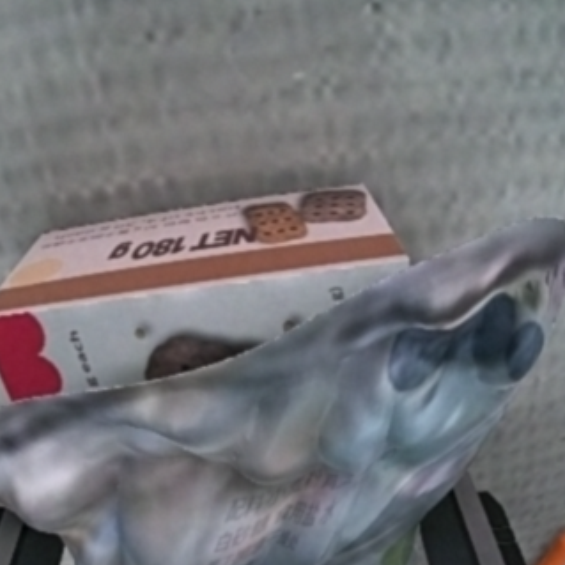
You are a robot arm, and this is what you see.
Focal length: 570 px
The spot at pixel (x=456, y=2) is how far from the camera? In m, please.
Somewhere near 0.136 metres.

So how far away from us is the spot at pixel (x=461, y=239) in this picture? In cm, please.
About 16.9 centimetres.

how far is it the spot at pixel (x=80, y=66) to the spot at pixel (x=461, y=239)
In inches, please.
4.8 inches

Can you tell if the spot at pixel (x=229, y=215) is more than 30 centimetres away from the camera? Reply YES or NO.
NO

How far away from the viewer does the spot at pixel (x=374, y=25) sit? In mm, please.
138 millimetres, roughly.

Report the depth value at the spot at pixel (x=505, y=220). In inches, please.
It's roughly 6.5 inches from the lens.

